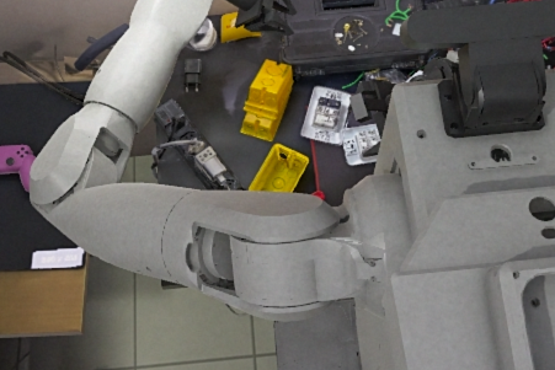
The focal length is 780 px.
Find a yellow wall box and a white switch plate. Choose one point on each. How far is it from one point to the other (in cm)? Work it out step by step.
Yellow wall box: at (254, 124), depth ≈ 152.8 cm
White switch plate: at (334, 101), depth ≈ 156.7 cm
Offset across the image ≈ 16.5 cm
Depth offset = 156.7 - 152.8 = 3.9 cm
Straight-line distance = √(offset across the image² + depth offset²) = √(16.5² + 3.9²) = 17.0 cm
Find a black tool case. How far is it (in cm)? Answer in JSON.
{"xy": [323, 47], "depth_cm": 158.5}
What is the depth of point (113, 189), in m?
0.995
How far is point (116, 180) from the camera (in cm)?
113.0
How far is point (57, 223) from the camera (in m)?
1.048
